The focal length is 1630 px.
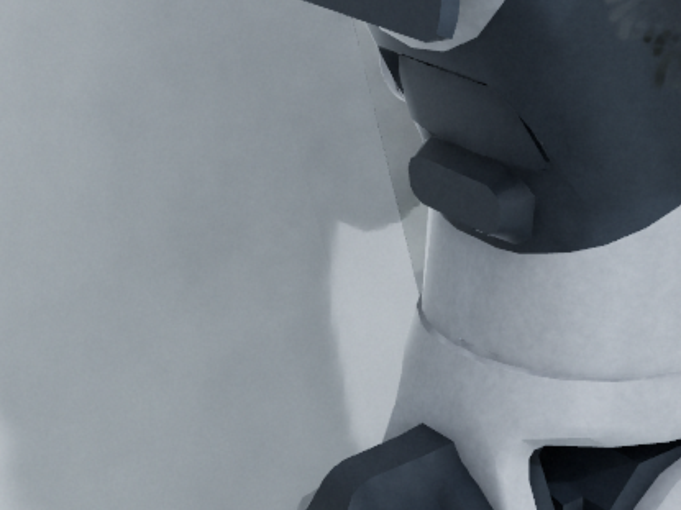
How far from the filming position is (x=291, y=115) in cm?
130.8

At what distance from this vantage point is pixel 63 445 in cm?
128.0

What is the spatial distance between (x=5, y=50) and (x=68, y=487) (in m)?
0.344

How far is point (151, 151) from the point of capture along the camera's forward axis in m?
1.254

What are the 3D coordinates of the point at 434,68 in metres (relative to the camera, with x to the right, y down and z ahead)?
(0.051, -0.101, 0.883)

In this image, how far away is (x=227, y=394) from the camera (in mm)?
1345

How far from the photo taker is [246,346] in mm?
1343

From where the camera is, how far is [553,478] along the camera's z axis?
3.080ft

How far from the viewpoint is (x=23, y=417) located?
4.124 feet

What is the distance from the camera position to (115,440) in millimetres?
1303

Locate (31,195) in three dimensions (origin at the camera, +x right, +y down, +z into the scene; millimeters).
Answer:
(-221, -42, 1215)

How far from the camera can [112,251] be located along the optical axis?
1.259 metres

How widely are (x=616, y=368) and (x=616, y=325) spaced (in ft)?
0.083

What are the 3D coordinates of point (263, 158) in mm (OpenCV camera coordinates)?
(-60, -76, 1305)

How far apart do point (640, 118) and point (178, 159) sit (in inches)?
20.77
